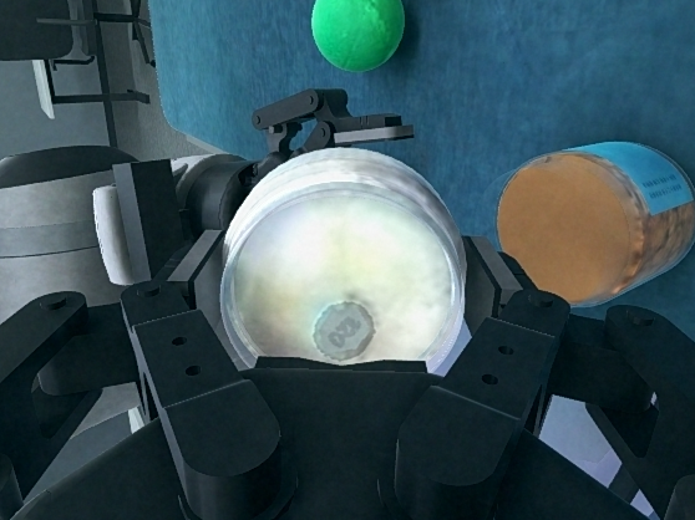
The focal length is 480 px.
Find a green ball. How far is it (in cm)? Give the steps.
Location: (359, 34)
Edges: (311, 21), (404, 21)
Size in pixels = 404 - 311 = 93 px
Physical size ≈ 6.0 cm
Depth = focal length * physical size / size in pixels = 480 * 6.0 / 93 = 31.0 cm
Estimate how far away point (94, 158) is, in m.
0.35
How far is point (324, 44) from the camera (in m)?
0.32
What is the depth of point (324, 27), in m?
0.31
